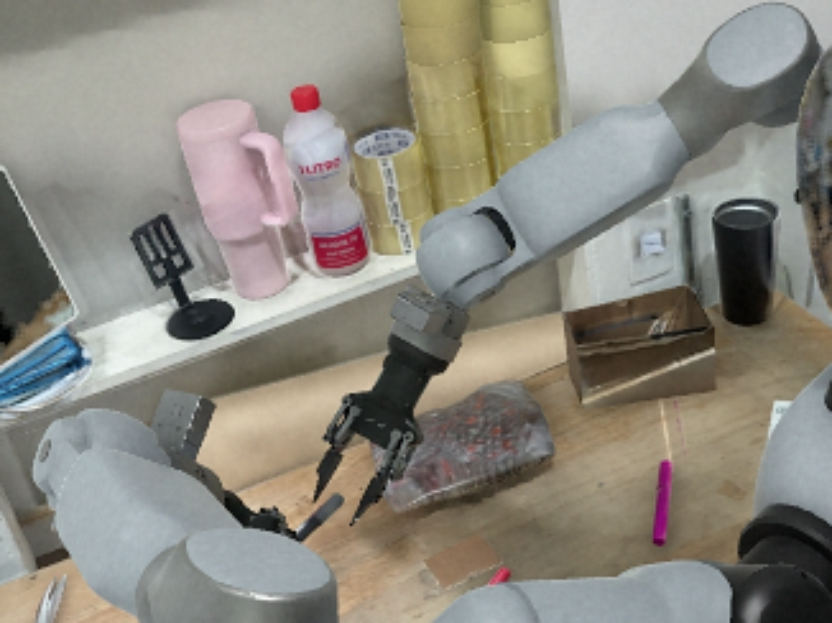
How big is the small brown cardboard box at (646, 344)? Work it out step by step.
Real span ~ 19.8 cm
Endpoints: (566, 356), (714, 335)
Span in the image = sqrt((714 - 566)**2 + (356 - 335)**2) = 149 px
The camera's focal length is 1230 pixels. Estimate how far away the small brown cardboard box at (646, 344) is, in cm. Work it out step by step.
Depth = focal length * real span / span in the image = 1230 * 19.8 / 149 = 163.4 cm
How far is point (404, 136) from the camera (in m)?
1.58
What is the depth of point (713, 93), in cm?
116.2
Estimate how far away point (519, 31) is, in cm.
150.7
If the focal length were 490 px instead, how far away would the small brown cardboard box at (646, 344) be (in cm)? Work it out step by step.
Depth = focal length * real span / span in the image = 490 * 19.8 / 149 = 65.1 cm
